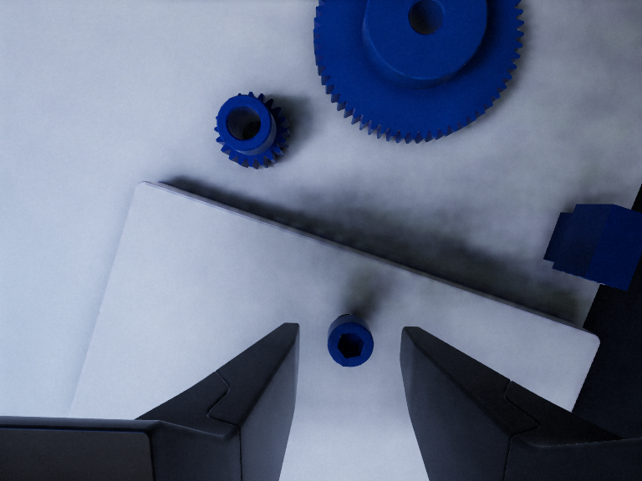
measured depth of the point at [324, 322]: 0.124 m
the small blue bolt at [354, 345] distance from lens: 0.114 m
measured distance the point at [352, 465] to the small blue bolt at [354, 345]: 0.044 m
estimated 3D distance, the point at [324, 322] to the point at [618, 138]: 0.112 m
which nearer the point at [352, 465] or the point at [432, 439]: The point at [432, 439]
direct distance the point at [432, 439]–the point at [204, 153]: 0.106 m
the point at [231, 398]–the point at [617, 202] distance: 0.137 m
